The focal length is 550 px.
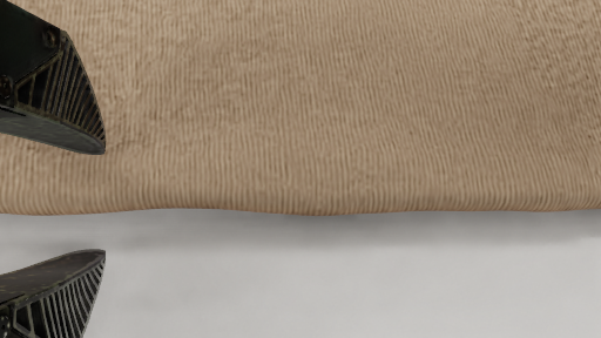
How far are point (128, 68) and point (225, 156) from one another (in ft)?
0.192

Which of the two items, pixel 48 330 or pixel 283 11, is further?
pixel 283 11

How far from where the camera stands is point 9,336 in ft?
0.415

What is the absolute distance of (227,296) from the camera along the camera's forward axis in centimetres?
20.9

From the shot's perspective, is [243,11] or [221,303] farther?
[243,11]

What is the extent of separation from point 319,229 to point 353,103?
0.052 metres

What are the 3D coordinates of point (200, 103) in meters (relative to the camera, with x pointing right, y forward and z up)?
(-0.040, 0.221, 0.026)

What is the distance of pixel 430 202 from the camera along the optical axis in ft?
0.695

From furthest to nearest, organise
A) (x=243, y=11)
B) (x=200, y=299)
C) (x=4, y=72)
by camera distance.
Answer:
(x=243, y=11) → (x=200, y=299) → (x=4, y=72)

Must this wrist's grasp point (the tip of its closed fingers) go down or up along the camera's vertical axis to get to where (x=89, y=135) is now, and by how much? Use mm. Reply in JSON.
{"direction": "up", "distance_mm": 22}

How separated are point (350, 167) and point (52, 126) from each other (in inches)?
4.09

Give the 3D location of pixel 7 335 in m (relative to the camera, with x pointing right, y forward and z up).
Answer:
(-0.067, 0.126, -0.038)

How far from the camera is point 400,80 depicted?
0.229m

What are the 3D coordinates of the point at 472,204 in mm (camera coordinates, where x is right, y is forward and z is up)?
(66, 213, -14)

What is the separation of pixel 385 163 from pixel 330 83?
42mm

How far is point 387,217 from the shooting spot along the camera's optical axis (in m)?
0.225

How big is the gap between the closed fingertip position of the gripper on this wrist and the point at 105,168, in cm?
1.3

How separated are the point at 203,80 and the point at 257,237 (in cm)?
6.7

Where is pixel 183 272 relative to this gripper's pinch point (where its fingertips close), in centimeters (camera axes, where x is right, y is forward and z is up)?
(3.0, 1.3, -2.8)

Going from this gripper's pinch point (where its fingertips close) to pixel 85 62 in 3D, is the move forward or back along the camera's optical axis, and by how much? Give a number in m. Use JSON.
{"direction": "forward", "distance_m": 0.028}

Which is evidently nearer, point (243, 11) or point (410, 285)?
point (410, 285)

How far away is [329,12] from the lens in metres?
0.242

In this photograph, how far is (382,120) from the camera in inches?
8.67

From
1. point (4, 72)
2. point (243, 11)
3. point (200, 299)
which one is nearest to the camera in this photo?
point (4, 72)

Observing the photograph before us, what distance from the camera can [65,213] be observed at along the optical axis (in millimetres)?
201

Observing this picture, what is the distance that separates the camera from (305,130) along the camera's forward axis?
216 mm

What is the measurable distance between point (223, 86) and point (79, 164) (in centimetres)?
6.3
